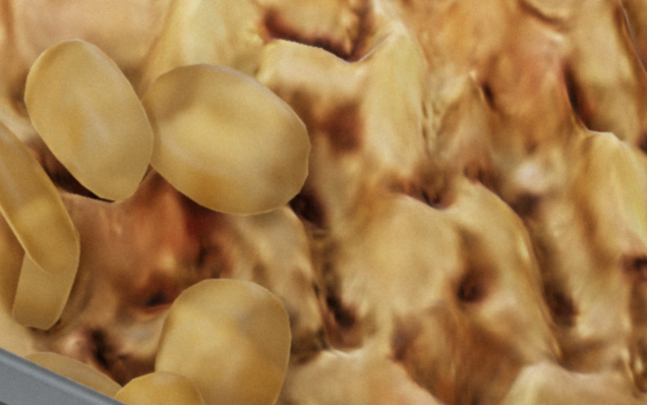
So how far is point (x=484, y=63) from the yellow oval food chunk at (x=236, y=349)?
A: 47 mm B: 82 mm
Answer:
B
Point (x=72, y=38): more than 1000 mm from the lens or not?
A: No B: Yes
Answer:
A
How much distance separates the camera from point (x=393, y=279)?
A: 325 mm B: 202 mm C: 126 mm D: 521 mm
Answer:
D
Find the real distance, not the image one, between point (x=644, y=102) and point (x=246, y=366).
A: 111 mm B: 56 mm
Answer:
A
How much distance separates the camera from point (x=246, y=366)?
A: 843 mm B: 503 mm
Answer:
B
